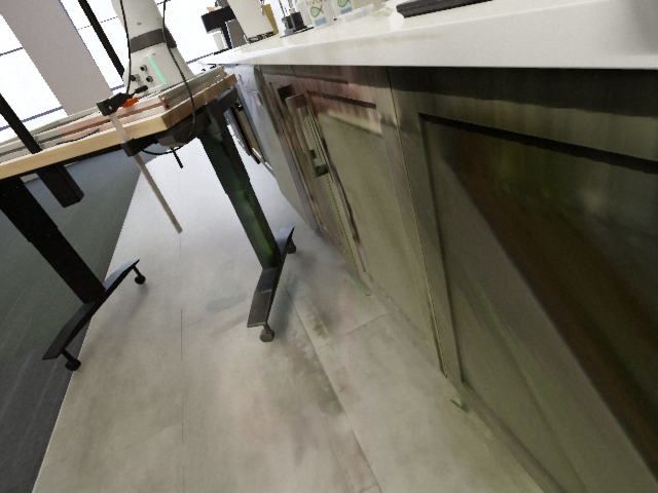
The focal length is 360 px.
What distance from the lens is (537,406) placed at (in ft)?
1.812

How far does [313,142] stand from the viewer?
1.075 m

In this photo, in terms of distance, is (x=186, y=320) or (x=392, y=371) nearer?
(x=392, y=371)

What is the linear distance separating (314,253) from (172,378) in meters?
0.773

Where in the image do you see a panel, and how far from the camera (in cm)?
(259, 98), 143.3 cm

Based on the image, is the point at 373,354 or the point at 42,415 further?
the point at 42,415

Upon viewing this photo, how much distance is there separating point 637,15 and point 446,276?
0.475 metres

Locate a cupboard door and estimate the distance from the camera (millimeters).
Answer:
[387,245], 885 millimeters

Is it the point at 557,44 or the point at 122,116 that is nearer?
the point at 557,44

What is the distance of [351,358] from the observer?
1138 mm

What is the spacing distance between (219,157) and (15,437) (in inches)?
48.98

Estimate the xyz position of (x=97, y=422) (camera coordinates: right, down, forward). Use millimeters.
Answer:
(-784, 596, 1234)

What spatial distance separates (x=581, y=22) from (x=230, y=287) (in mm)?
1606

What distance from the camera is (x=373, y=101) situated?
1.939 feet

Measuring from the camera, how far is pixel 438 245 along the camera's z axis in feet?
1.985

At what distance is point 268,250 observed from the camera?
1374 mm

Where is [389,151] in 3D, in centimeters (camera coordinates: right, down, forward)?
(10.2, -16.2, 62.1)

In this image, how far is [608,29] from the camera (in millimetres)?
217

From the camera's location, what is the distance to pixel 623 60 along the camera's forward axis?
0.217 meters
